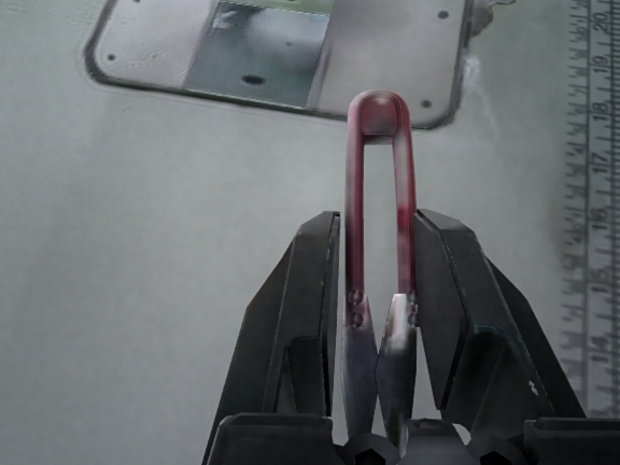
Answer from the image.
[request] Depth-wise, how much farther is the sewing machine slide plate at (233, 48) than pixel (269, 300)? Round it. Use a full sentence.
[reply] The additional distance from the camera to the sewing machine slide plate at (233, 48), beyond pixel (269, 300), is 11 centimeters.
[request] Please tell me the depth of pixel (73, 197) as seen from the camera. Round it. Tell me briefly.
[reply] Measured from the camera, pixel (73, 197) is 18 centimeters away.
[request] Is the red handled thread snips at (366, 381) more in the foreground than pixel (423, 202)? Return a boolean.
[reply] true
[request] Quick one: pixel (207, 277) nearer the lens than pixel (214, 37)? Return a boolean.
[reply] true
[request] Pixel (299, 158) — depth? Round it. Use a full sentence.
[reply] From the viewpoint of this photo, pixel (299, 158) is 17 centimeters away.
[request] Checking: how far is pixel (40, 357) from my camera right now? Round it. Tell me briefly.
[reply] Pixel (40, 357) appears at a camera distance of 16 centimeters.
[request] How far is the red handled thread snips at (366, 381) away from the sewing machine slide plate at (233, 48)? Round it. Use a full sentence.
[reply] The real-world distance between the red handled thread snips at (366, 381) and the sewing machine slide plate at (233, 48) is approximately 17 centimeters.
